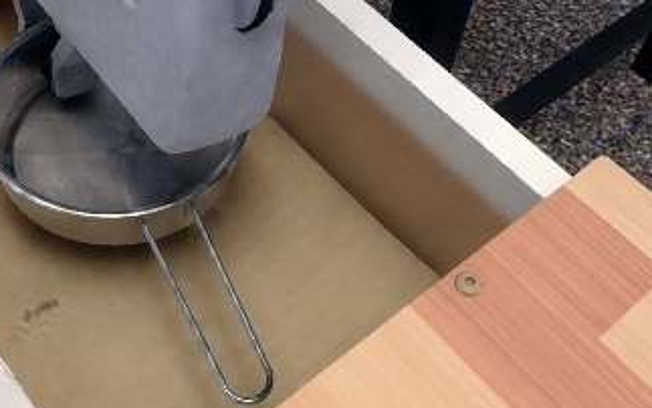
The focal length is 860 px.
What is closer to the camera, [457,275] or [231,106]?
[457,275]

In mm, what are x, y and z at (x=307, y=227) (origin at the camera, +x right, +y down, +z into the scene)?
(-7, 9, 332)

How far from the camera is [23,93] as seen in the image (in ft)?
1.09

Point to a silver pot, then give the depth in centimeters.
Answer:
(69,182), 31.8 centimeters

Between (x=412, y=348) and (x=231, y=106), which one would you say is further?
(x=231, y=106)

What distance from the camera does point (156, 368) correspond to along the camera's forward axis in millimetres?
300

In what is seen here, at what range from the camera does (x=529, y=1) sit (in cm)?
108.2

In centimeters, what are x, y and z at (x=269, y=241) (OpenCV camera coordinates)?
(-2.2, 1.4, 32.8)

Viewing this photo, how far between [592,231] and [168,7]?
12.7 centimetres

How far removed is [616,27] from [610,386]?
69.5cm

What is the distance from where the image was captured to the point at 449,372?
204 millimetres

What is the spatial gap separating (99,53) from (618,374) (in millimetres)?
174

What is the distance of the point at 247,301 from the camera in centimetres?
31.5

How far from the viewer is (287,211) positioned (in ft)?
1.10

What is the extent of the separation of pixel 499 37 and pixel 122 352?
828 mm

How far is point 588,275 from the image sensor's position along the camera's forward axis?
0.731ft

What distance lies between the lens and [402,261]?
325 millimetres
